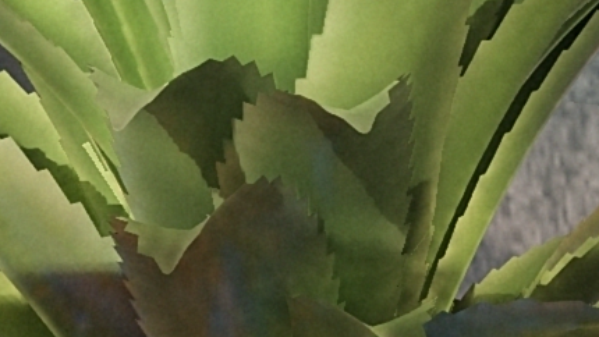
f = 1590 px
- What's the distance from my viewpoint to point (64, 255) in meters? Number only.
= 0.121
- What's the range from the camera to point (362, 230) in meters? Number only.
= 0.110
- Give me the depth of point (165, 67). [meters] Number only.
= 0.142
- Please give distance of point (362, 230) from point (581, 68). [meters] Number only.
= 0.032
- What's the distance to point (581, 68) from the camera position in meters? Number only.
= 0.132
